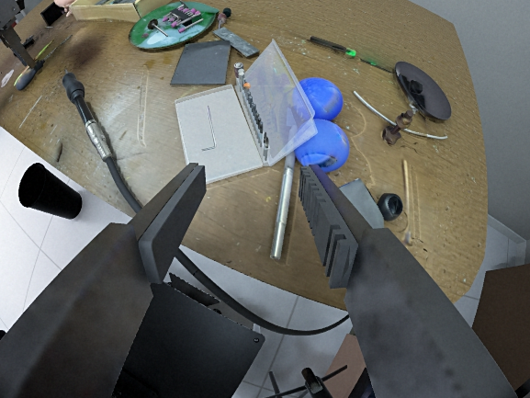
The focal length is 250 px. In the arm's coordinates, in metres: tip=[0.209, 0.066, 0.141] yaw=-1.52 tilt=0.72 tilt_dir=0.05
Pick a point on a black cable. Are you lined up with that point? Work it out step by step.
Black cable: at (260, 322)
Going straight down, the gripper lands at: (255, 227)
Offset right in the picture ≈ 0.005 m
Offset up in the picture ≈ -0.083 m
Picture right, in the arm's axes = (cos(yaw), sin(yaw)) = (cos(-1.52), sin(-1.52)) = (0.051, -0.999)
Picture up, in the arm's axes = (-sin(yaw), cos(yaw)) = (0.999, 0.051)
Move = offset right × picture right + offset up × picture up = 0.005 × (0.051, -0.999) + (-0.083) × (0.999, 0.051) = (-0.083, -0.009) m
Target = tip + move = (0.209, 0.066) + (-0.083, -0.009) = (0.126, 0.057) m
Length of the move = √((-0.083)² + (-0.009)²) = 0.083 m
Lined up (within 0.02 m)? 0.083 ≥ 0.02, so no
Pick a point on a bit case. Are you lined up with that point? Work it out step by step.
Bit case: at (273, 89)
Going straight down, the gripper lands at: (255, 227)
Offset right in the picture ≈ 0.013 m
Offset up in the picture ≈ 0.112 m
Picture right, in the arm's axes = (cos(yaw), sin(yaw)) = (cos(-1.52), sin(-1.52)) = (0.051, -0.999)
Picture up, in the arm's axes = (-sin(yaw), cos(yaw)) = (0.999, 0.051)
Move = offset right × picture right + offset up × picture up = 0.013 × (0.051, -0.999) + 0.112 × (0.999, 0.051) = (0.113, -0.007) m
Target = tip + move = (0.209, 0.066) + (0.113, -0.007) = (0.322, 0.059) m
Length of the move = √(0.113² + (-0.007)²) = 0.113 m
Lined up (within 0.02 m)? 0.113 ≥ 0.02, so no
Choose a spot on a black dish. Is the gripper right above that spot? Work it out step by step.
Black dish: at (435, 100)
Going straight down, the gripper lands at: (255, 227)
Offset right in the picture ≈ 0.227 m
Offset up in the picture ≈ 0.153 m
Picture right, in the arm's axes = (cos(yaw), sin(yaw)) = (cos(-1.52), sin(-1.52)) = (0.051, -0.999)
Picture up, in the arm's axes = (-sin(yaw), cos(yaw)) = (0.999, 0.051)
Move = offset right × picture right + offset up × picture up = 0.227 × (0.051, -0.999) + 0.153 × (0.999, 0.051) = (0.164, -0.219) m
Target = tip + move = (0.209, 0.066) + (0.164, -0.219) = (0.373, -0.153) m
Length of the move = √(0.164² + (-0.219)²) = 0.274 m
Lined up (within 0.02 m)? 0.274 ≥ 0.02, so no
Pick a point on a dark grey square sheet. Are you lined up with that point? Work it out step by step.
Dark grey square sheet: at (200, 56)
Going straight down, the gripper lands at: (255, 227)
Offset right in the picture ≈ -0.068 m
Offset up in the picture ≈ 0.191 m
Picture right, in the arm's axes = (cos(yaw), sin(yaw)) = (cos(-1.52), sin(-1.52)) = (0.051, -0.999)
Picture up, in the arm's axes = (-sin(yaw), cos(yaw)) = (0.999, 0.051)
Move = offset right × picture right + offset up × picture up = -0.068 × (0.051, -0.999) + 0.191 × (0.999, 0.051) = (0.187, 0.078) m
Target = tip + move = (0.209, 0.066) + (0.187, 0.078) = (0.396, 0.144) m
Length of the move = √(0.187² + 0.078²) = 0.203 m
Lined up (within 0.02 m)? 0.203 ≥ 0.02, so no
